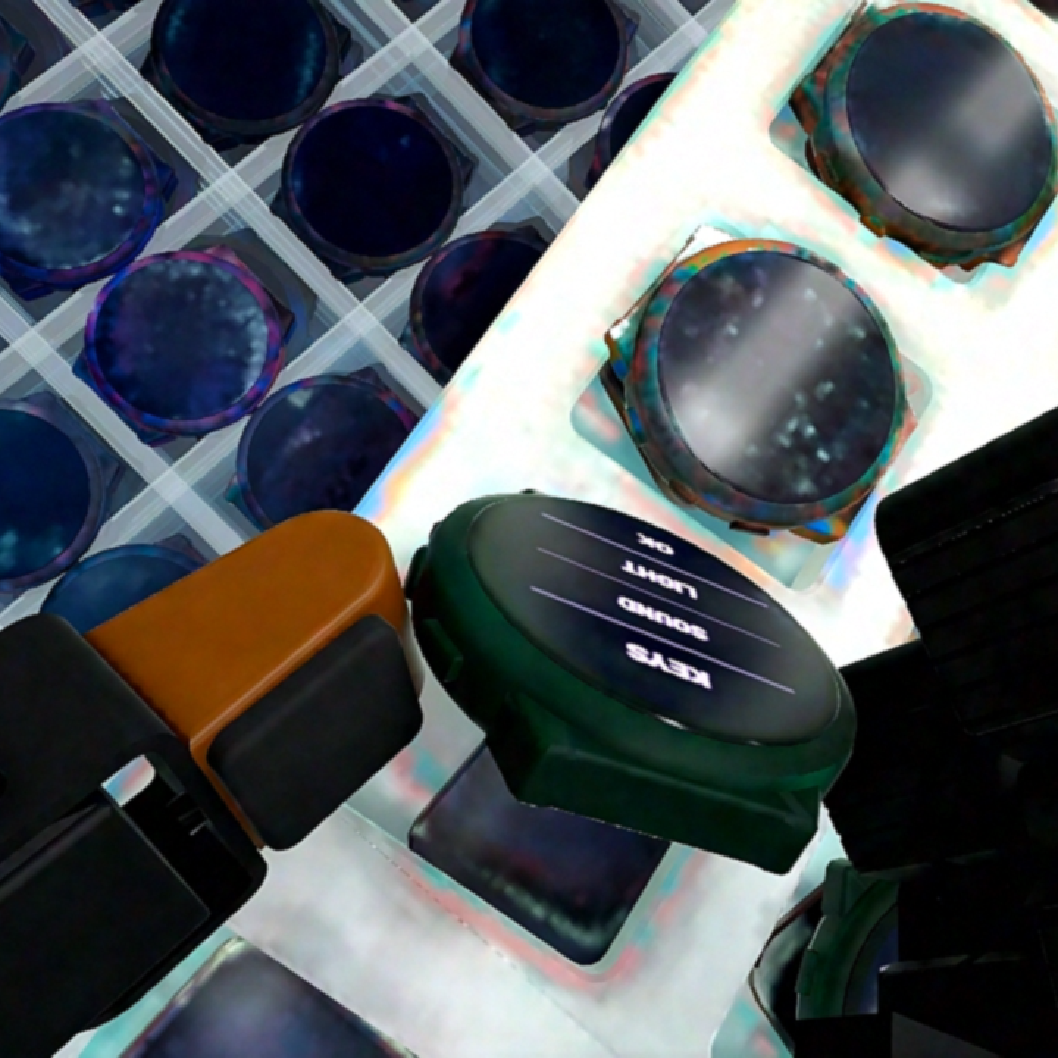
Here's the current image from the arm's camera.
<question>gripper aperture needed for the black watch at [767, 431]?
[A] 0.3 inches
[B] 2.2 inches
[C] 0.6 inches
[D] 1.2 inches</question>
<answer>B</answer>
